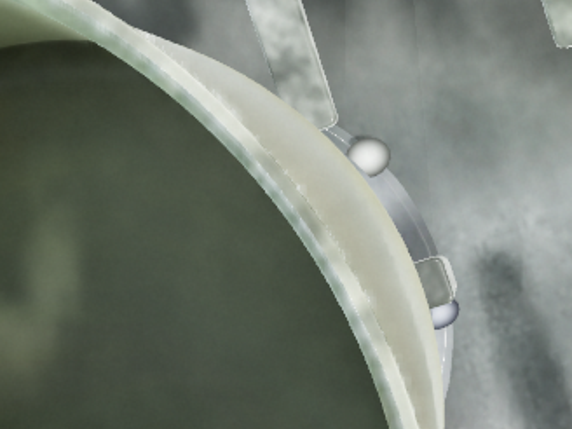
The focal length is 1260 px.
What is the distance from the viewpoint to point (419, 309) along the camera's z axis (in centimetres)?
22.2

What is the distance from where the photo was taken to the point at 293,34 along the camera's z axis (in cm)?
25.9

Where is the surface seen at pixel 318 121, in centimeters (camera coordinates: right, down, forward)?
(0.7, -1.9, 26.0)

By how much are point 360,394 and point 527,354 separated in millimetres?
78

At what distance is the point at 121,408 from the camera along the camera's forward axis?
10.69 inches

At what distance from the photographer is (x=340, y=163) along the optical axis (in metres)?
0.229

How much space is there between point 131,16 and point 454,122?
3.47 inches

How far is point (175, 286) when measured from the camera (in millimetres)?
266

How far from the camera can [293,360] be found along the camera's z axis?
0.860ft

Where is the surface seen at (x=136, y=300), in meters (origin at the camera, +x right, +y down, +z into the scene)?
(-0.031, 0.018, 0.268)

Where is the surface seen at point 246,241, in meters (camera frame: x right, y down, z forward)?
(-0.008, 0.006, 0.262)

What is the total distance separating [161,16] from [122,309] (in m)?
0.096

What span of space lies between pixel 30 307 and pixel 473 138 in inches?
4.63

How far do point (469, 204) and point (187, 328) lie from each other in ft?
0.298

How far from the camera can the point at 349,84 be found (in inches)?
12.80

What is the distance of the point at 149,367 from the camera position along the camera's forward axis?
0.269 meters

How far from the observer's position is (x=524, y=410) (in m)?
0.324
